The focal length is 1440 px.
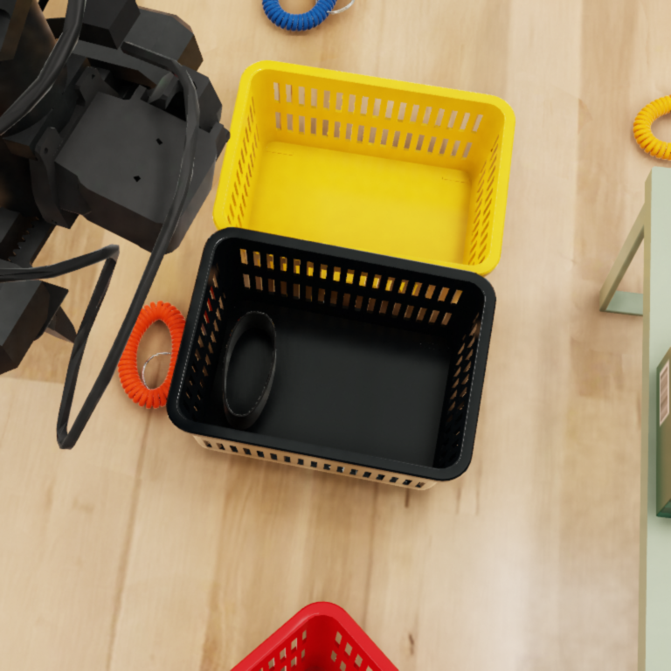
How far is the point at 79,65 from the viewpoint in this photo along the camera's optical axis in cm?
59.2

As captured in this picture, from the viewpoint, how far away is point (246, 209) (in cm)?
81.7

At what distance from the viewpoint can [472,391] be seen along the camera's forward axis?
28.26 inches

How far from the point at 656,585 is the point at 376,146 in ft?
1.089

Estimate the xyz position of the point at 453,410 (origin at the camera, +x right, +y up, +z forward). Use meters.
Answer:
(0.062, -0.039, 0.751)

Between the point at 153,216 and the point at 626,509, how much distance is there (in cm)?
32.2

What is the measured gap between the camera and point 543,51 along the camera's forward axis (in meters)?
0.886

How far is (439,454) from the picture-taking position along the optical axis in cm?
76.0

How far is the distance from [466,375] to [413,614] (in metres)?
0.125

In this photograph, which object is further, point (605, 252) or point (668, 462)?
point (605, 252)

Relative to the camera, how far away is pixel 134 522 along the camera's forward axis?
74.5 centimetres

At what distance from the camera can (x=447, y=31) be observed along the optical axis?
888 mm

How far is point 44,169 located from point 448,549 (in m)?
0.300

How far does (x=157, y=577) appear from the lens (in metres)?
0.734

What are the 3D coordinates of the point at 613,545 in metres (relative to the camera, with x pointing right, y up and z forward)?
(0.146, -0.110, 0.755)

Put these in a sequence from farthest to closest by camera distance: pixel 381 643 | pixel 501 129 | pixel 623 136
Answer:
pixel 623 136
pixel 501 129
pixel 381 643

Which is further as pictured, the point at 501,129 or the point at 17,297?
the point at 501,129
